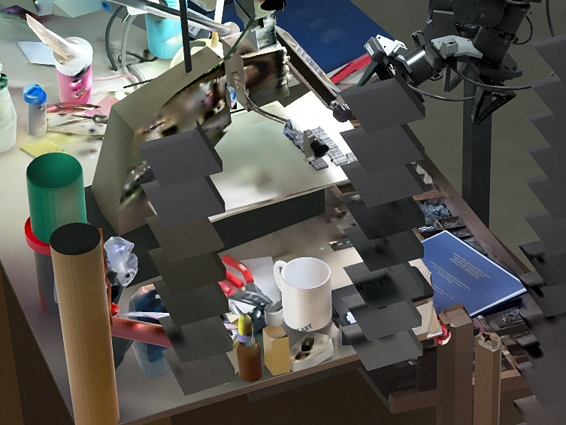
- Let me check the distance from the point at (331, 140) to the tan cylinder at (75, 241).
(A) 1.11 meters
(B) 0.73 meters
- B
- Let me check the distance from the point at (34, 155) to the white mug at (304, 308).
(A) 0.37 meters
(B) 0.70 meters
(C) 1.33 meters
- B
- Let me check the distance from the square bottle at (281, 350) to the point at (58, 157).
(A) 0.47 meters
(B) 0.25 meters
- A
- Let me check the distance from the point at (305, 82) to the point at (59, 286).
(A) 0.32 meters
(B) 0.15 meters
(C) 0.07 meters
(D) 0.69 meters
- D
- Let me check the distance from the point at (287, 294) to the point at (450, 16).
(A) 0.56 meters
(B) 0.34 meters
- A
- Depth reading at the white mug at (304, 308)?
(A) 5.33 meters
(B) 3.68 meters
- B
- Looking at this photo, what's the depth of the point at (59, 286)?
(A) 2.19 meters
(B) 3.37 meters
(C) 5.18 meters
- B
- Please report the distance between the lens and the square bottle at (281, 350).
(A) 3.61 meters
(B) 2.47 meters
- A
